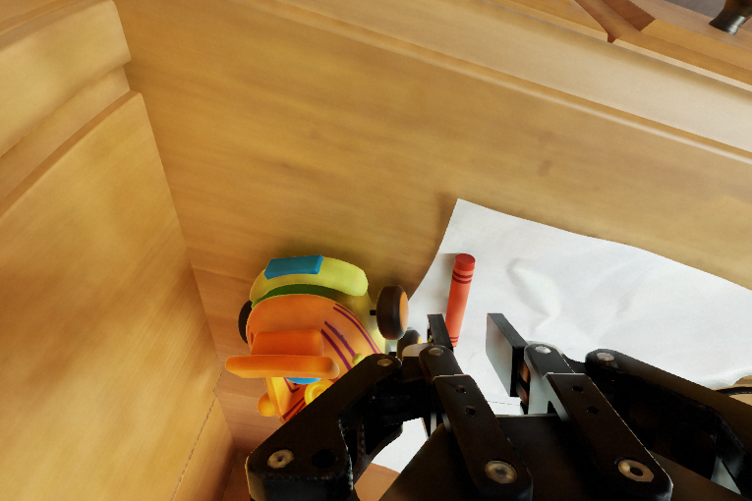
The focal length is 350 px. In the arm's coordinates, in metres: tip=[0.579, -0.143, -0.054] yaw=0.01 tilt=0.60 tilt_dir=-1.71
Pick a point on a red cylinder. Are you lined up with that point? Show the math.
Red cylinder: pixel (461, 297)
Going straight down, the gripper lands at: (462, 303)
Offset right in the image ≈ -0.001 m
Offset up in the image ≈ 0.006 m
Image right, in the arm's axes = (cos(yaw), sin(yaw)) = (cos(0.01), sin(0.01)) = (1.000, 0.010)
Image up, in the arm's axes = (-sin(yaw), cos(yaw)) = (-0.010, 1.000)
Move = offset right × image right + offset up × image up = -0.001 × (1.000, 0.010) + 0.006 × (-0.010, 1.000) = (-0.001, 0.006) m
Target = tip + move = (0.579, -0.143) + (-0.001, 0.006) = (0.578, -0.137) m
Length of the move = √((-0.001)² + 0.006²) = 0.006 m
Lined up (within 0.02 m)? 0.006 < 0.02, so yes
